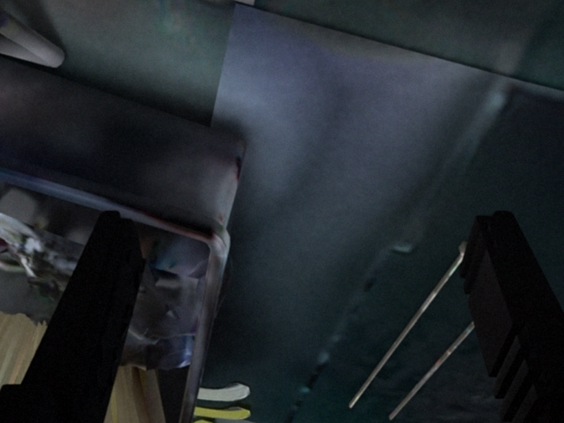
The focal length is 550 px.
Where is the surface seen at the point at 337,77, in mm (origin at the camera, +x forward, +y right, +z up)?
(193, 19, 47)

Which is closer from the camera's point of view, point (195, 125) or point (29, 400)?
point (29, 400)

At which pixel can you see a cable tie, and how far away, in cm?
[415,317], 27.0 cm

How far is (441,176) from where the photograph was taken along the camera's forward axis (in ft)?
0.700

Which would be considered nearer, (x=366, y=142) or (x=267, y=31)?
(x=267, y=31)

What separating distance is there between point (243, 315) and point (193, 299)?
0.365ft

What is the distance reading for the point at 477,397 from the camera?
312 mm

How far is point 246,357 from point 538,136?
0.684 feet

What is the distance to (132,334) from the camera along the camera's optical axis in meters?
0.211

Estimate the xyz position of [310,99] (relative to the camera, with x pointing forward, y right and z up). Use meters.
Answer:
(0.201, 0.010, 0.041)

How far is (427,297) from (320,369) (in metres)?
0.093

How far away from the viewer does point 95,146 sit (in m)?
0.189

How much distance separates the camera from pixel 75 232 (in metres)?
0.184

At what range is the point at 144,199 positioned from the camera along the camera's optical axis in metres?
0.172

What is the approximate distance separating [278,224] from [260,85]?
71 millimetres

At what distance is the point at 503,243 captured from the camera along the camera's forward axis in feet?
0.320

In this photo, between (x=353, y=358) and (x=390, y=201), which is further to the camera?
(x=353, y=358)

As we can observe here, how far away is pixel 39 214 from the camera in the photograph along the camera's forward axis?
186 mm

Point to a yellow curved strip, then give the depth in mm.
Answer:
(241,413), 369 mm
